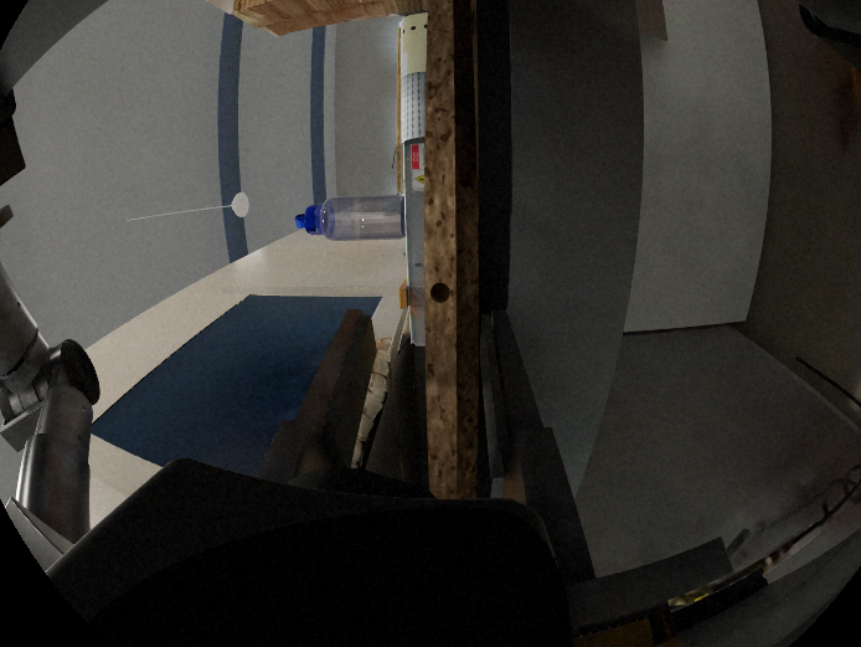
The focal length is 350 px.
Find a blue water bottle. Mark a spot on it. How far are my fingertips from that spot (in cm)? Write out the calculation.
Where the fingertips would meet: pixel (426, 333), depth ≈ 9.9 cm
Blue water bottle: pixel (385, 209), depth ≈ 70.9 cm
Forward = object depth − fingertip depth = 70.9 − 9.9 = 61.0 cm
Right of the fingertips ≈ -13.0 cm
Down from the fingertips ≈ -15.3 cm
Total distance = √(forward² + right² + down²) = √(61.0² + (-13.0)² + (-15.3)²) = 64.2 cm
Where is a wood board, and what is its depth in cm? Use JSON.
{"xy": [447, 460], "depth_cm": 9.0}
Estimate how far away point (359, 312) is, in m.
0.10
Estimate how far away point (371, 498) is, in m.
0.01
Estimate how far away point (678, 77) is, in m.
0.63
